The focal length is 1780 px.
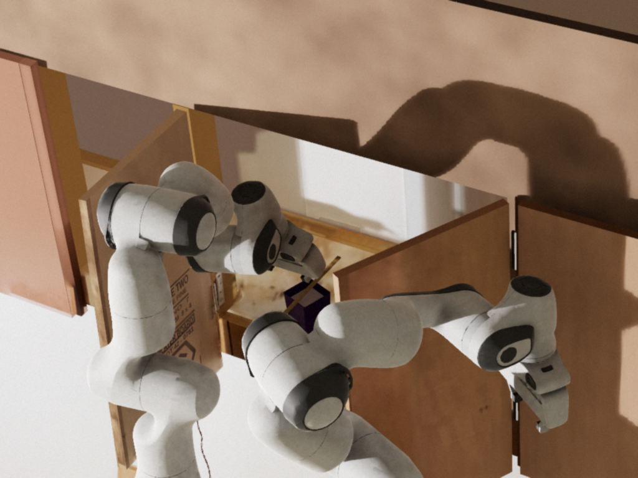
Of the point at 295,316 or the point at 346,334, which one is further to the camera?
the point at 295,316

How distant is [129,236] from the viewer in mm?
3103

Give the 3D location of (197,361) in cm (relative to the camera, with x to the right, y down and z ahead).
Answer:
(-26.3, 26.6, 385.4)

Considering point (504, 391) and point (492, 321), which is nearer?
point (492, 321)

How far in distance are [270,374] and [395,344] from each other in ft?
0.68

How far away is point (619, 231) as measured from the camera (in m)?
3.13

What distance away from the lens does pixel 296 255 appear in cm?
355.1

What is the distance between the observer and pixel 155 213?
10.092ft

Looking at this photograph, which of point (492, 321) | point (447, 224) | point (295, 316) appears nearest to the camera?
point (492, 321)

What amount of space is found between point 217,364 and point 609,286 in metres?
1.06

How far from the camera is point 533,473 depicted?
3613 mm

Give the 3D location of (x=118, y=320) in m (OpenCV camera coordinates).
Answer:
(-0.354, 0.144, 3.127)

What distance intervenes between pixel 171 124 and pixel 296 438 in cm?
89.9

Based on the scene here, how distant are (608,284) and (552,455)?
492 mm

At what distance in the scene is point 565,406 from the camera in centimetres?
306.2

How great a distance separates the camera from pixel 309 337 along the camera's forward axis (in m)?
2.80

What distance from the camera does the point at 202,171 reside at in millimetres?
3186

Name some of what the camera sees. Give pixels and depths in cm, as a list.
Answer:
- long brown wooden stick (314,282): 382.4 cm
